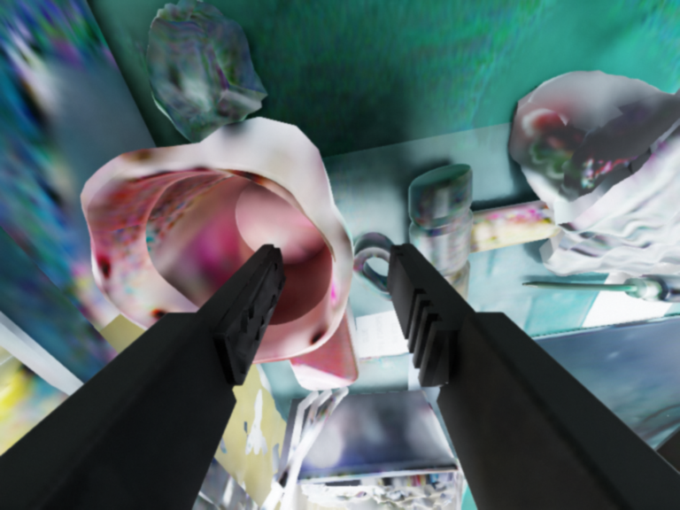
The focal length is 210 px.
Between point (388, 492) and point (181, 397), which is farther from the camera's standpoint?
point (388, 492)

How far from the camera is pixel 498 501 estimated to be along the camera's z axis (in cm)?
2.6

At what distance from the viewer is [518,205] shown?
11.3cm

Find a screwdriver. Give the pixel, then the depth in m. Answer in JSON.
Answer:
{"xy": [670, 287], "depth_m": 0.130}

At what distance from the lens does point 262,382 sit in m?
0.189

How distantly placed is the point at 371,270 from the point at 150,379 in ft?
0.417

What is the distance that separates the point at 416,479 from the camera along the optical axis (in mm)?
160

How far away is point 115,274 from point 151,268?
1.2 centimetres

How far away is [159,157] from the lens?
1.72 inches

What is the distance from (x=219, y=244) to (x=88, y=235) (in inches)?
1.75

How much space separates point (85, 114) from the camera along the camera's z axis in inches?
3.16

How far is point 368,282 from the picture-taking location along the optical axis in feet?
0.442

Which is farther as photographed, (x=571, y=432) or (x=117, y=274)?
(x=117, y=274)

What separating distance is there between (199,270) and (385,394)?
7.94 inches

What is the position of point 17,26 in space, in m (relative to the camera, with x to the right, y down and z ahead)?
(-0.101, -0.072, 0.065)

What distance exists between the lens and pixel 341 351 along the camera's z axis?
0.137 m

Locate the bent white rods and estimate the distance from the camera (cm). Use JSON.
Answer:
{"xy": [310, 430], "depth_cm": 15.3}

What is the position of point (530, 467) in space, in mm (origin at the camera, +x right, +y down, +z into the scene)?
(20, 22, 22)

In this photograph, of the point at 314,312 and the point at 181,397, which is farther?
the point at 314,312
